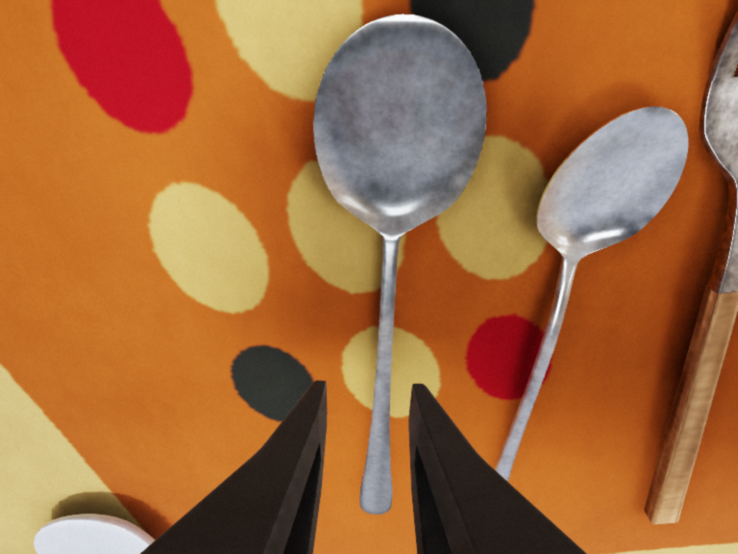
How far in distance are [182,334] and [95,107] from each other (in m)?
0.072

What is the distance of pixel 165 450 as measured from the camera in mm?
170

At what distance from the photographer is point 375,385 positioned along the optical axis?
14.8 cm

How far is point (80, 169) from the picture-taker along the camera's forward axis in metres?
0.116

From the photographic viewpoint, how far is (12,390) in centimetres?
15.5

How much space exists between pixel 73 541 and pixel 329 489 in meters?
0.124

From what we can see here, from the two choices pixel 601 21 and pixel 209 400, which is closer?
pixel 601 21

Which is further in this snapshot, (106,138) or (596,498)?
(596,498)

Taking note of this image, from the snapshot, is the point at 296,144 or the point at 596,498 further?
the point at 596,498

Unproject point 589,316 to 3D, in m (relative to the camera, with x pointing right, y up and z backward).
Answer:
(0.072, -0.013, -0.136)

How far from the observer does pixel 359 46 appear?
0.086 metres

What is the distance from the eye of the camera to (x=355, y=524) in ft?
0.626

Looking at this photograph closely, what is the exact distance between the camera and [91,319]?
140 mm

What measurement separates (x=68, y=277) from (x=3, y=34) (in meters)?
0.067

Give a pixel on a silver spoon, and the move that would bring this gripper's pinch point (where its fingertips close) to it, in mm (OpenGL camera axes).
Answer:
[397,149], offset (7, 64, 3)

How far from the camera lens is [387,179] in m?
0.113

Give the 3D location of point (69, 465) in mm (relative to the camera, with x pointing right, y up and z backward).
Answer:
(-125, -79, -175)
